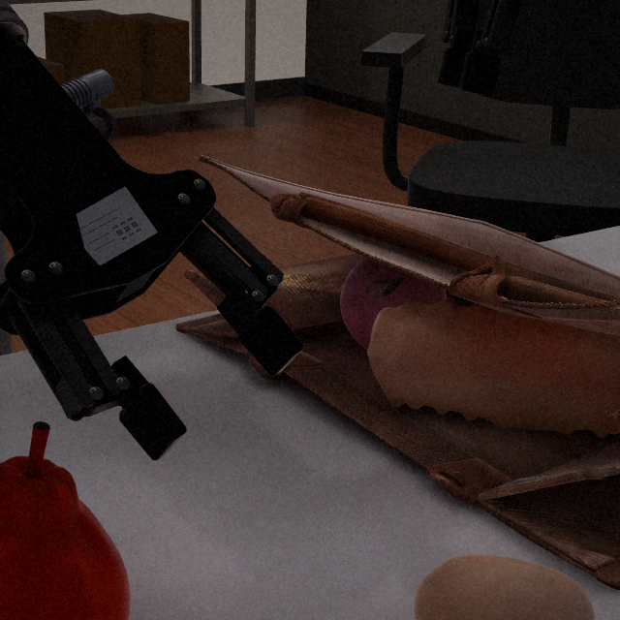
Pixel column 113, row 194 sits 441 mm from the camera.
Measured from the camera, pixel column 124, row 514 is 589 mm away.
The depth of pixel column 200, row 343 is 793 mm.
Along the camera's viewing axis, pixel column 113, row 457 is 644 mm out.
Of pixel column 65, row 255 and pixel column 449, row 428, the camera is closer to pixel column 65, row 255.
